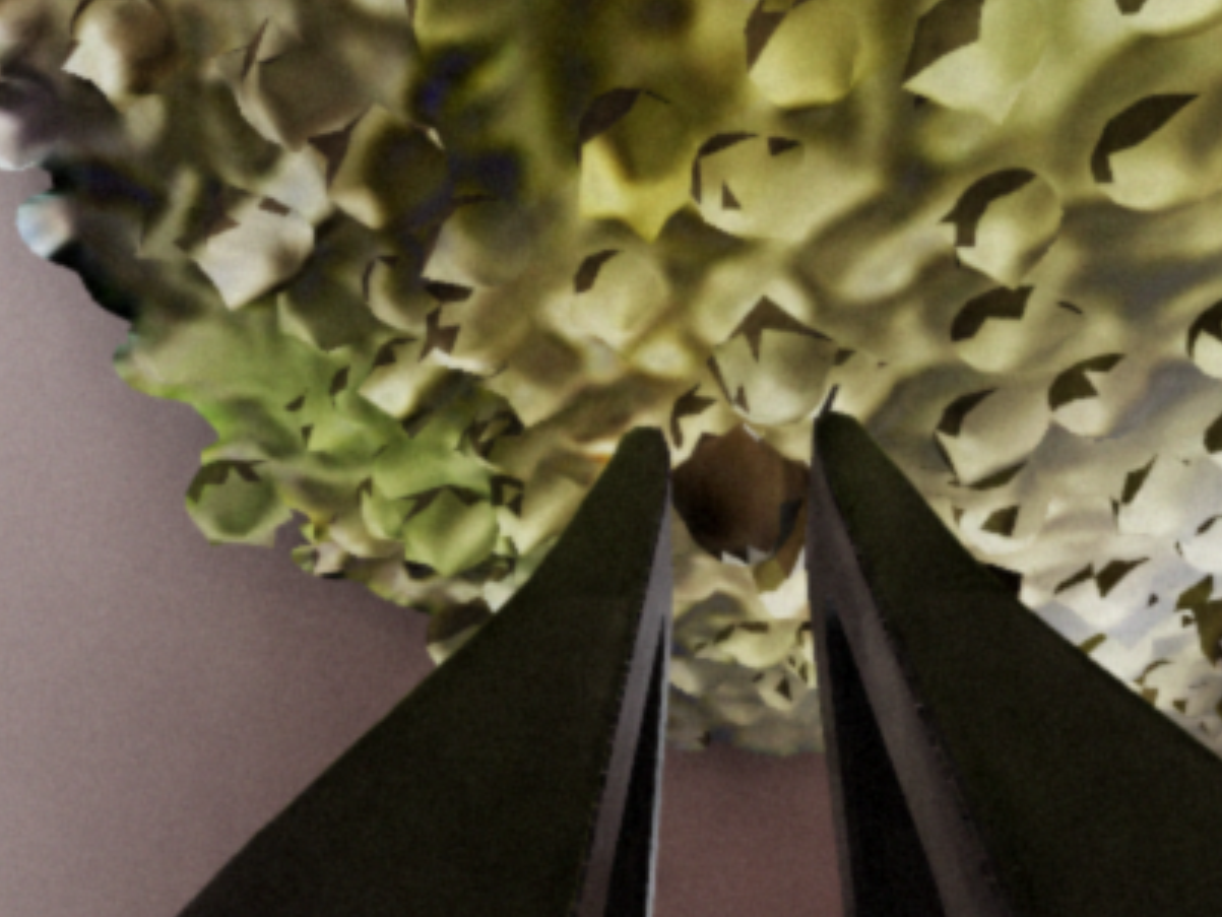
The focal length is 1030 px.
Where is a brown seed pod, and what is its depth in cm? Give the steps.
Pixel: (735, 479)
Opposite edges: (686, 459), (792, 535)
Apparent size = √((792 − 686)² + (535 − 459)²) = 130 px
Physical size ≈ 1.2 cm
Distance from the camera = focal length × physical size / apparent size = 1030 × 1.2 / 130 = 9.5 cm
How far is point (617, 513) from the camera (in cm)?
8.3
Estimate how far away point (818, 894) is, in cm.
24.6
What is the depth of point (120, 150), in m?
0.136
